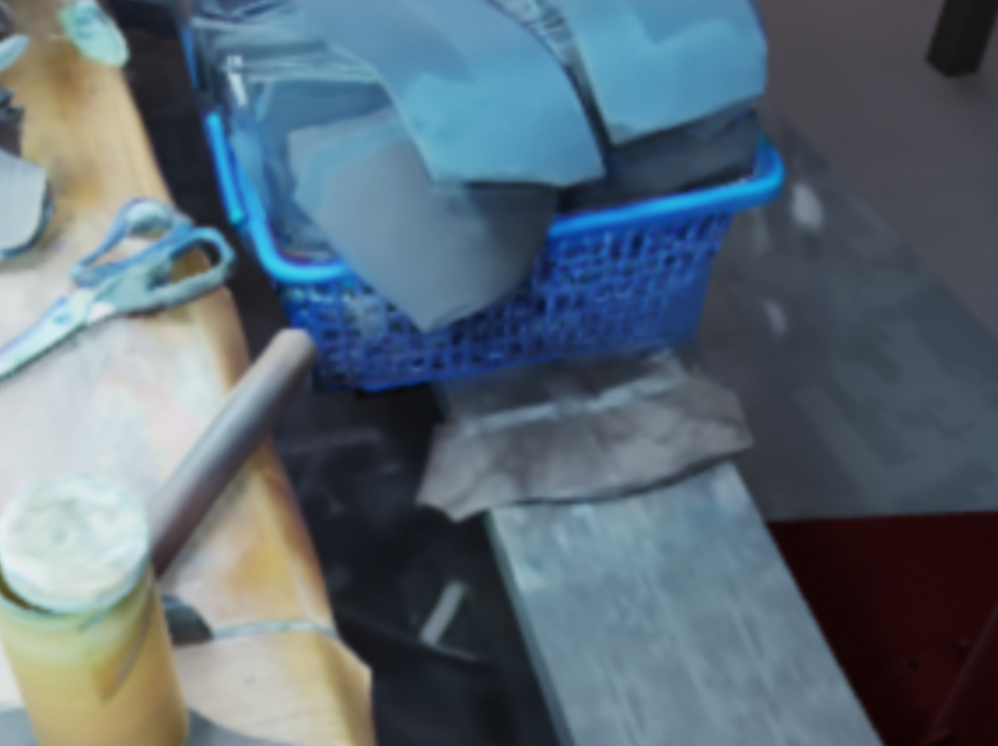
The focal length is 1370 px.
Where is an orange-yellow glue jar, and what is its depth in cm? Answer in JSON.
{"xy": [99, 719], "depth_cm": 52.9}
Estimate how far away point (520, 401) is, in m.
1.14
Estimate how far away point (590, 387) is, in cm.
114.4
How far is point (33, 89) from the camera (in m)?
0.96
